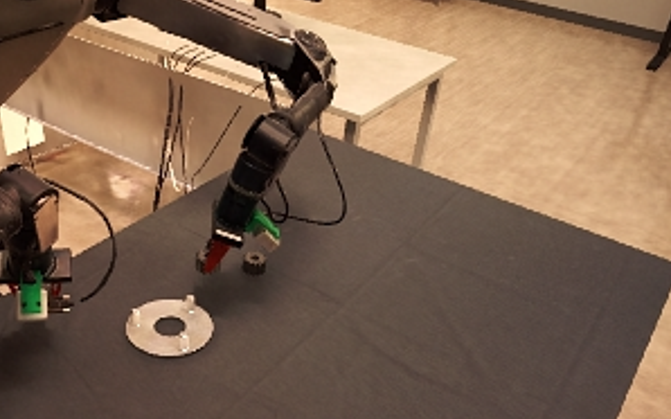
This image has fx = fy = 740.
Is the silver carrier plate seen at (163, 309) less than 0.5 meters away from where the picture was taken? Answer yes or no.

No.

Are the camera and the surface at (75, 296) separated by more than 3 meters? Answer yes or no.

No.

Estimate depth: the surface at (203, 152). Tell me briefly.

Estimated at 2.44 meters.

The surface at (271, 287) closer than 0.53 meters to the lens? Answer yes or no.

No.

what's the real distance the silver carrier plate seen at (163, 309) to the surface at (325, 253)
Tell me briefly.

Roughly 0.35 meters in a straight line.

